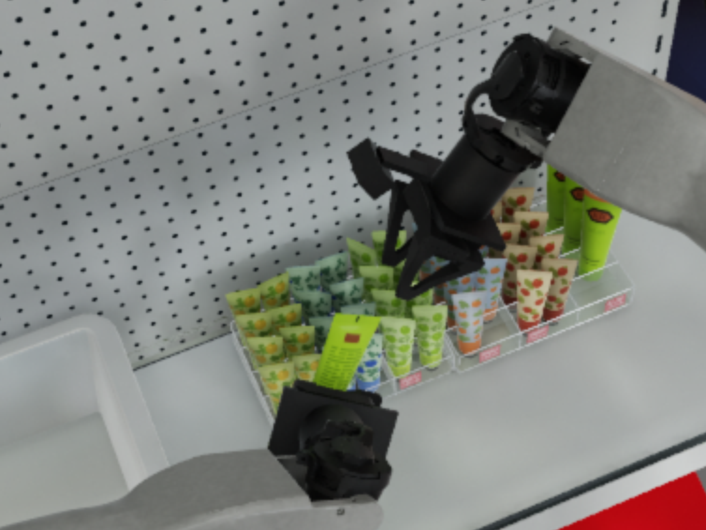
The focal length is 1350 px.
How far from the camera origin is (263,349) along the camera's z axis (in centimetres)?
138.3

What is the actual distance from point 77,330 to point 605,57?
63.9 centimetres

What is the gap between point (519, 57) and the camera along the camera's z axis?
3.462 feet

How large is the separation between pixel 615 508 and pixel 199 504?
0.85 m

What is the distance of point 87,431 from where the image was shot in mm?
1449

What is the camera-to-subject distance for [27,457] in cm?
143.4

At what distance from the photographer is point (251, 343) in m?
1.38

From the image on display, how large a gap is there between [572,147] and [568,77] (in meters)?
0.07

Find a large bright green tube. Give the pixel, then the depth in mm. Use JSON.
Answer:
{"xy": [360, 330], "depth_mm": 1202}

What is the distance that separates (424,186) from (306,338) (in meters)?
0.31

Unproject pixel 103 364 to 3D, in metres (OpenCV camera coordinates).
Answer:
(-0.254, 0.101, 1.359)

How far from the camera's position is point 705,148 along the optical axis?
3.184ft

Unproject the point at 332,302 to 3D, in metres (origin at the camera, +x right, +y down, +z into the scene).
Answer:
(-0.023, 0.042, 1.480)

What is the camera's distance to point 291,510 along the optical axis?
97.1 cm

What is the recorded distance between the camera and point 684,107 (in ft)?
3.21
